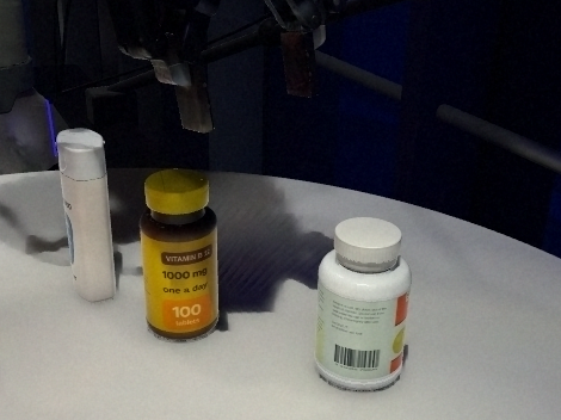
What distance separates the white shampoo bottle seen at 93,261 from the brown bottle seen at 192,292? Answer in inches. Roughly is fine. Leave out the unit. Answer: 3
How far away does the brown bottle seen at 192,292 sit from the point where this was shot? Answer in inches. Roughly is fine. Leave out the unit. Answer: 19
The spot at pixel 468,65 and the spot at pixel 51,364: which one is nearer to the camera? Answer: spot at pixel 51,364
how far apart the spot at pixel 221,153 and the spot at pixel 468,65
Answer in inches. Roughly is fine. Leave out the unit. Answer: 44
I'm wondering how far the spot at pixel 189,360 is from the spot at pixel 51,364. Answer in inches. Roughly is fine. Leave out the unit. Answer: 3
Which of these is closer to the viewer: the spot at pixel 531,397 or the white shampoo bottle seen at 93,261? Answer: spot at pixel 531,397
Which is the far one, the spot at pixel 221,153 or the spot at pixel 456,357? Answer: spot at pixel 221,153
please estimate depth for the spot at pixel 90,408
Answer in inches. Roughly is fine. Leave out the unit. Answer: 17
